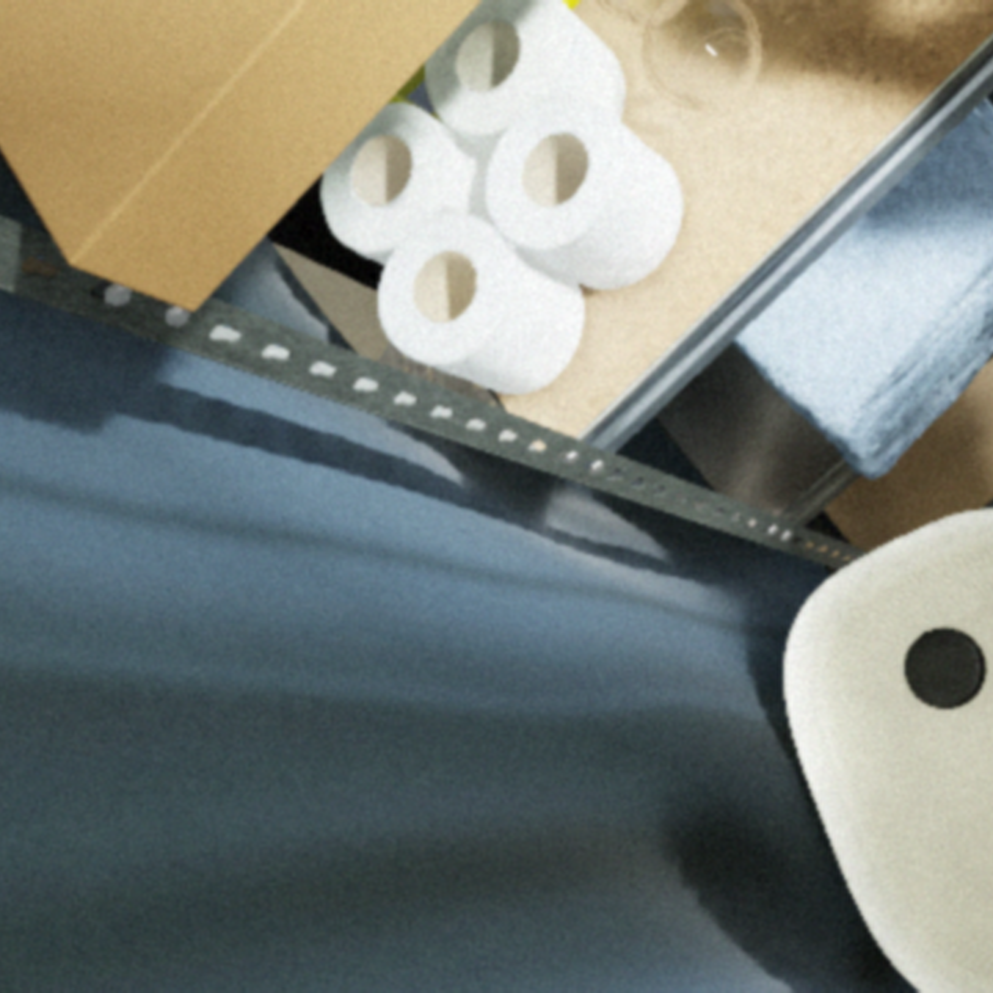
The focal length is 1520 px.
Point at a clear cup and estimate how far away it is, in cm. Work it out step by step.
Pixel: (715, 70)
Opposite edges: (642, 57), (766, 57)
Apparent size = 766 - 642 = 124 px
Physical size ≈ 8.3 cm
Depth = focal length * physical size / apparent size = 1520 * 8.3 / 124 = 101.7 cm
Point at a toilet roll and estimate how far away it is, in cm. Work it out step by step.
Pixel: (473, 307)
Opposite edges: (388, 260), (573, 352)
Apparent size = sqrt((573 - 388)^2 + (352 - 260)^2) = 207 px
Physical size ≈ 14.1 cm
Depth = focal length * physical size / apparent size = 1520 * 14.1 / 207 = 103.5 cm
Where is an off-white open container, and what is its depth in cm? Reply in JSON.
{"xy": [961, 820], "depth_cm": 146.4}
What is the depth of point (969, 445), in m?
1.79
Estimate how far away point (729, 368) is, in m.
1.47
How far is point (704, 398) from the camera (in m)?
1.47
